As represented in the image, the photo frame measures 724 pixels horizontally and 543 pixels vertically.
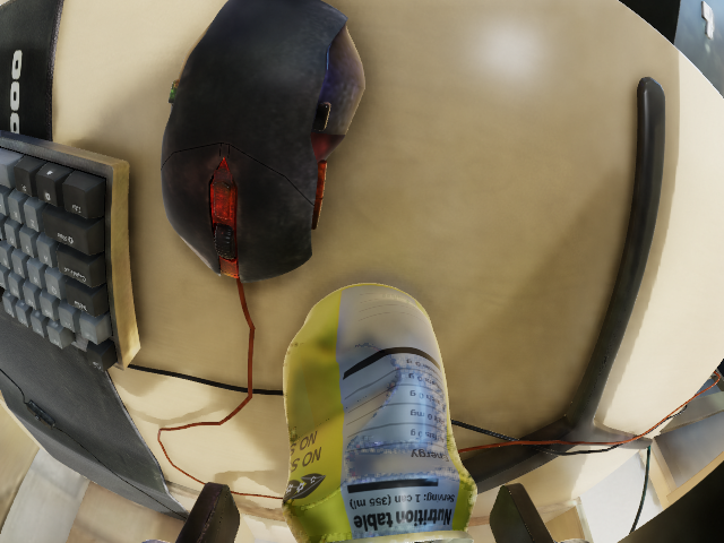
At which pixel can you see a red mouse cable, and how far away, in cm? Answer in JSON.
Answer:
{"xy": [250, 363], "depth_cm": 17.5}

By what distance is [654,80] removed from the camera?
0.088 meters

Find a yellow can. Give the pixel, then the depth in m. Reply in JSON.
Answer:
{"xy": [380, 488], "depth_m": 0.066}

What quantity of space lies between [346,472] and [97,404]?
1.098ft

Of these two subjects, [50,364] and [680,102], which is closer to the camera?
[680,102]

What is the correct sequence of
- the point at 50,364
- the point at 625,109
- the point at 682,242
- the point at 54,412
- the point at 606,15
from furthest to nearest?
the point at 54,412, the point at 50,364, the point at 682,242, the point at 625,109, the point at 606,15

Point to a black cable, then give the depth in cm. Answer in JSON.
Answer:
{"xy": [240, 388], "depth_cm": 19.7}

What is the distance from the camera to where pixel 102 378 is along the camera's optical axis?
20.9 cm

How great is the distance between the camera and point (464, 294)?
0.158m

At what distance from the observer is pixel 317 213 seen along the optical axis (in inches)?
4.45

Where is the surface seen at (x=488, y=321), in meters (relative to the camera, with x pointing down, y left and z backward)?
(0.028, -0.070, -0.167)

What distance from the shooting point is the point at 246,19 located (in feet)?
0.238

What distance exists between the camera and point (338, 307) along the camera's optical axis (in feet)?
0.433

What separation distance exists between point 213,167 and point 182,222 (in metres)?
0.032

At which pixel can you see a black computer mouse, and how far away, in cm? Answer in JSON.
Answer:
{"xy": [291, 82], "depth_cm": 7.7}

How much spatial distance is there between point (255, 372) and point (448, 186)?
16.0 cm

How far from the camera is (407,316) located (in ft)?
0.370

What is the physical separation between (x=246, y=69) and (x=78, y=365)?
0.302m

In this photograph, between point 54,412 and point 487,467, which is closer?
point 487,467

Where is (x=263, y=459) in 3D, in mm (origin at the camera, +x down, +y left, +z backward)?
(182, 96, -263)

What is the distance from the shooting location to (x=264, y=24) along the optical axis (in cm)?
7.2
